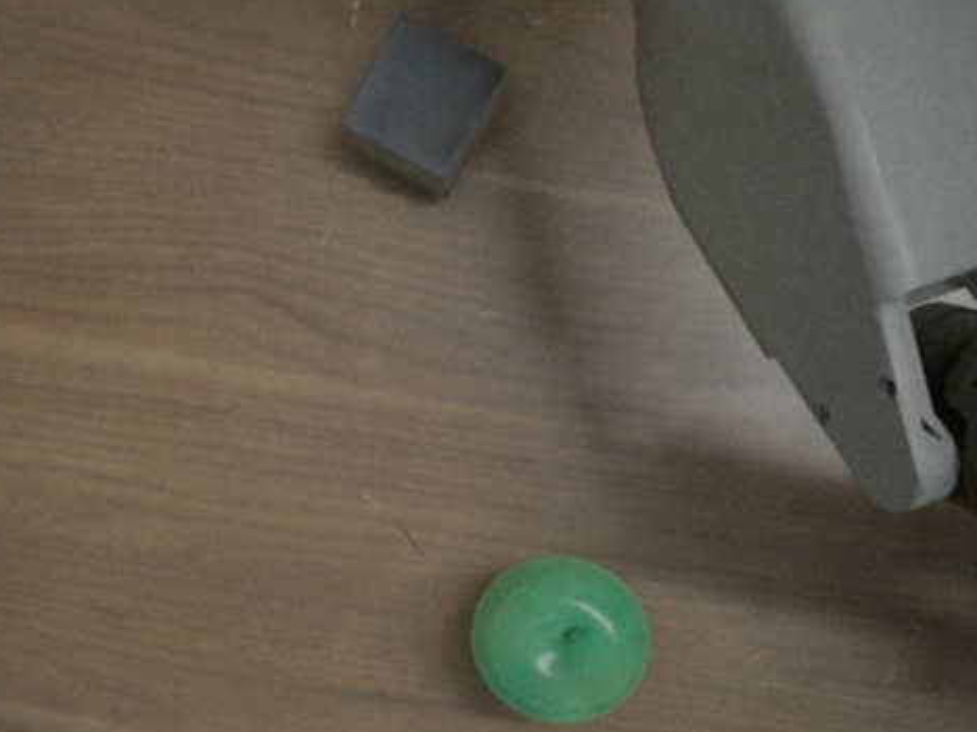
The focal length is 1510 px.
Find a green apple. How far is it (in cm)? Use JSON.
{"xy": [563, 632], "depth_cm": 60.9}
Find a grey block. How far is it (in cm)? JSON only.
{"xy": [413, 97], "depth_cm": 64.9}
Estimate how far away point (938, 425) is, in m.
0.424
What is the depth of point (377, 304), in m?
0.697
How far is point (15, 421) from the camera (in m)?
0.715
